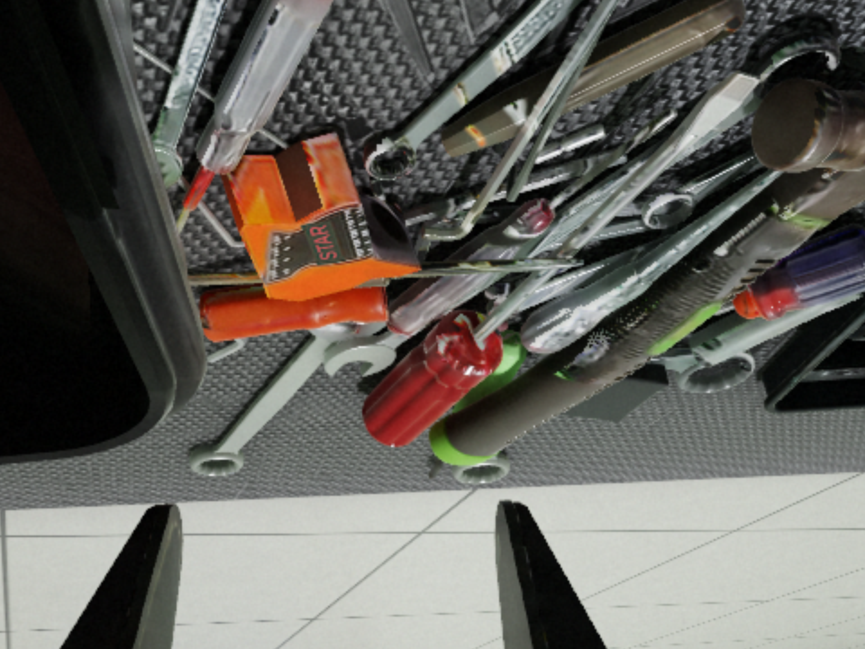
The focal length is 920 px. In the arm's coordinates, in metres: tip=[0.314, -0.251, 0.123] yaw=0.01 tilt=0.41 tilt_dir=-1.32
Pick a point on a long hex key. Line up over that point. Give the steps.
Long hex key: at (586, 40)
Spot straight below the gripper: above the picture
Gap right in the picture ≈ 0.076 m
Gap up in the picture ≈ -0.086 m
Picture right, in the arm's axes = (cos(yaw), sin(yaw)) = (cos(0.01), sin(0.01)) = (1.000, 0.010)
Picture up, in the arm's axes = (-sin(yaw), cos(yaw)) = (-0.010, 1.000)
Move = gap right · picture right + gap up · picture up = 0.076 · (1.000, 0.010) + (-0.086) · (-0.010, 1.000) = (0.077, -0.085) m
New position = tip + move = (0.314, -0.251) + (0.077, -0.085) = (0.391, -0.336) m
Distance to move = √(0.077² + (-0.085)²) = 0.115 m
Already lined up (within 0.02 m)? 0.115 ≥ 0.02, so no
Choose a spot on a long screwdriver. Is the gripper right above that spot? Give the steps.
Long screwdriver: at (420, 402)
Spot straight below the gripper: above the picture
Gap right in the picture ≈ 0.042 m
Gap up in the picture ≈ -0.269 m
Picture right, in the arm's axes = (cos(yaw), sin(yaw)) = (cos(0.01), sin(0.01)) = (1.000, 0.010)
Picture up, in the arm's axes = (-sin(yaw), cos(yaw)) = (-0.010, 1.000)
Move = gap right · picture right + gap up · picture up = 0.042 · (1.000, 0.010) + (-0.269) · (-0.010, 1.000) = (0.045, -0.269) m
New position = tip + move = (0.314, -0.251) + (0.045, -0.269) = (0.359, -0.520) m
Distance to move = √(0.045² + (-0.269)²) = 0.273 m
Lined up (within 0.02 m)? 0.273 ≥ 0.02, so no
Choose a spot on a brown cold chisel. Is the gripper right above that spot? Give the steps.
Brown cold chisel: at (678, 36)
Spot straight below the gripper: above the picture
Gap right in the picture ≈ 0.103 m
Gap up in the picture ≈ -0.092 m
Picture right, in the arm's axes = (cos(yaw), sin(yaw)) = (cos(0.01), sin(0.01)) = (1.000, 0.010)
Picture up, in the arm's axes = (-sin(yaw), cos(yaw)) = (-0.010, 1.000)
Move = gap right · picture right + gap up · picture up = 0.103 · (1.000, 0.010) + (-0.092) · (-0.010, 1.000) = (0.104, -0.091) m
New position = tip + move = (0.314, -0.251) + (0.104, -0.091) = (0.418, -0.342) m
Distance to move = √(0.104² + (-0.091)²) = 0.138 m
Lined up (within 0.02 m)? 0.138 ≥ 0.02, so no
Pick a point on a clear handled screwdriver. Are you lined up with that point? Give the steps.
Clear handled screwdriver: at (253, 78)
Spot straight below the gripper: above the picture
Gap right in the picture ≈ -0.010 m
Gap up in the picture ≈ -0.092 m
Picture right, in the arm's axes = (cos(yaw), sin(yaw)) = (cos(0.01), sin(0.01)) = (1.000, 0.010)
Picture up, in the arm's axes = (-sin(yaw), cos(yaw)) = (-0.010, 1.000)
Move = gap right · picture right + gap up · picture up = -0.010 · (1.000, 0.010) + (-0.092) · (-0.010, 1.000) = (-0.009, -0.092) m
New position = tip + move = (0.314, -0.251) + (-0.009, -0.092) = (0.305, -0.343) m
Distance to move = √((-0.009)² + (-0.092)²) = 0.092 m
Lined up (within 0.02 m)? 0.092 ≥ 0.02, so no
